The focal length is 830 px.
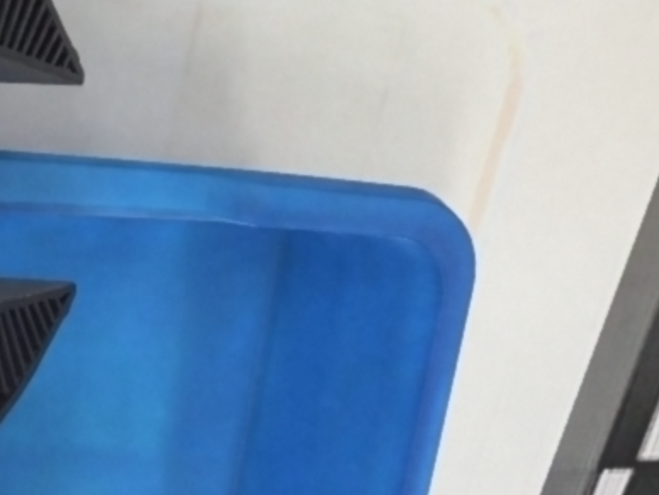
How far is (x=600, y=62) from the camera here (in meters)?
0.350

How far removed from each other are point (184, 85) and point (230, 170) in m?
0.071

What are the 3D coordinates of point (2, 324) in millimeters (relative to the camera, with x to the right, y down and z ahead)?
(-63, 15, 157)

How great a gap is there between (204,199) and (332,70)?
0.336 feet

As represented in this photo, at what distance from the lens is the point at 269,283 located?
30.3cm

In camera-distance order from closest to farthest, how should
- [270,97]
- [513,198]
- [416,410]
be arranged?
[416,410]
[270,97]
[513,198]

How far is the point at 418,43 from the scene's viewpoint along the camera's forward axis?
304 millimetres

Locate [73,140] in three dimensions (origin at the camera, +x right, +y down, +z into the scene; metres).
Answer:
(-0.079, -0.033, 0.256)

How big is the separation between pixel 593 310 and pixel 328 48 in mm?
195

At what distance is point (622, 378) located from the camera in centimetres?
166.3

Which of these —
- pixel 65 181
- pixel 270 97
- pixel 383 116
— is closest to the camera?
pixel 65 181

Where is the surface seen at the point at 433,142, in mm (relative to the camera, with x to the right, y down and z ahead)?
(40, -41, 322)

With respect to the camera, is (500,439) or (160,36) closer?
(160,36)

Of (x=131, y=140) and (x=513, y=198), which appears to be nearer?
(x=131, y=140)

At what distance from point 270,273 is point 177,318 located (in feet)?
0.123

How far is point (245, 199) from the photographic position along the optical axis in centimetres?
20.6

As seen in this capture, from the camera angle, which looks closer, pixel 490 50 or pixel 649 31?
pixel 490 50

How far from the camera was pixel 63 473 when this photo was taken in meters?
0.287

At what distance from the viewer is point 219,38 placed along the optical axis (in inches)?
10.55

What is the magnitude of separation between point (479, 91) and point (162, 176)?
0.165 meters

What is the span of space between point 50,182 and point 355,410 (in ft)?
0.434

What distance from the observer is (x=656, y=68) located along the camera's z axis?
1.203 ft

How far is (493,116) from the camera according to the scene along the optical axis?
33.2 cm
